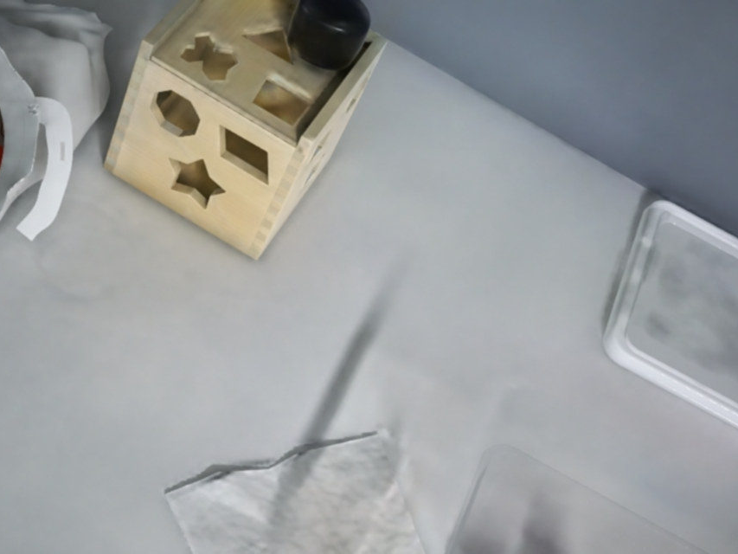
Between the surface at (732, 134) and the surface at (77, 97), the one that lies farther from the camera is the surface at (732, 134).
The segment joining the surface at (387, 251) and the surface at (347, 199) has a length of 0.06 m.
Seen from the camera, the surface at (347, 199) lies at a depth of 1.15 m.
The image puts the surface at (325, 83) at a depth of 1.03 m.
